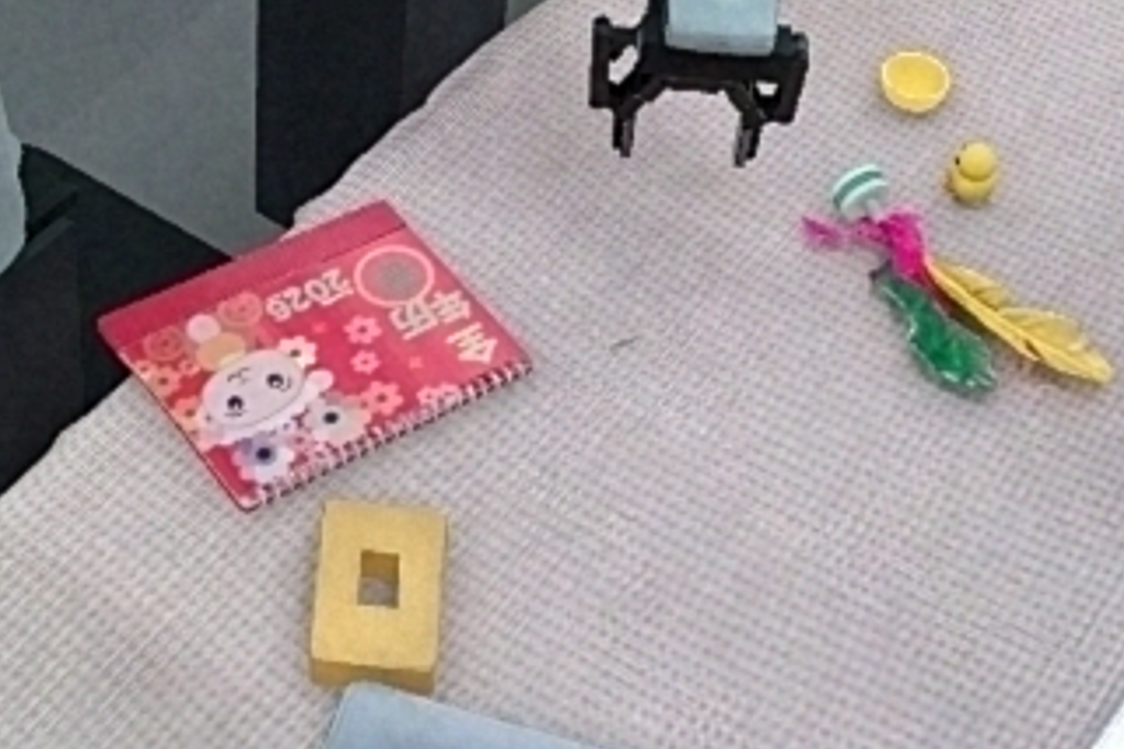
The yellow sponge block width? Tell me briefly. Looks like 0.07 meters.
So how far is the red calendar at (358, 376) from the colourful feather shuttlecock at (919, 281)? Tell me briefly. My estimate is 0.38 meters.
the yellow sponge block or the colourful feather shuttlecock nearer to camera
Tell me briefly. The yellow sponge block, by the look of it.
